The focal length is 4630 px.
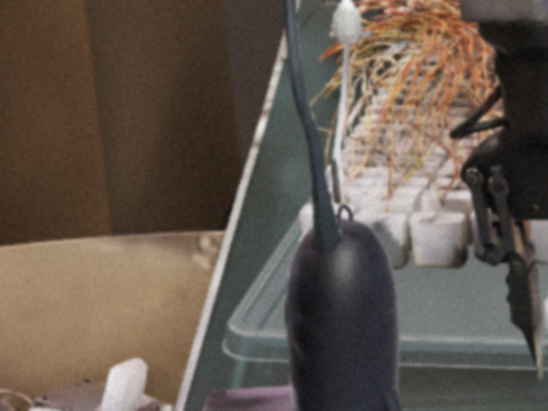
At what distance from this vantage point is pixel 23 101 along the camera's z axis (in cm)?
414.3

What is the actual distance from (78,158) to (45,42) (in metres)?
0.113

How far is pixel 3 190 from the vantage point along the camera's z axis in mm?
4182

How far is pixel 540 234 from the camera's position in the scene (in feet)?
8.313

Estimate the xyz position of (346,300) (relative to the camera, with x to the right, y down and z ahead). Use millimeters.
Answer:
(31, 40, 1978)

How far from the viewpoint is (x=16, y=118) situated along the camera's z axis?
415.1cm

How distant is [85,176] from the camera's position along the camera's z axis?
13.646 ft

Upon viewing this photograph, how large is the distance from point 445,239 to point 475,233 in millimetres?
18

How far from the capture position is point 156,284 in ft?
9.586

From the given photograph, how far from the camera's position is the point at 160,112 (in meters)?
4.342

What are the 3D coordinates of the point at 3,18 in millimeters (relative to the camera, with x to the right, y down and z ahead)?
(-239, -166, 4114)

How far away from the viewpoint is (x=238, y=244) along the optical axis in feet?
8.590

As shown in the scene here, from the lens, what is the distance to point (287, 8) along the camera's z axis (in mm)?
1922

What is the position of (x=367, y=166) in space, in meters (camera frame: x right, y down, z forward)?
(0.053, -0.022, 2.628)
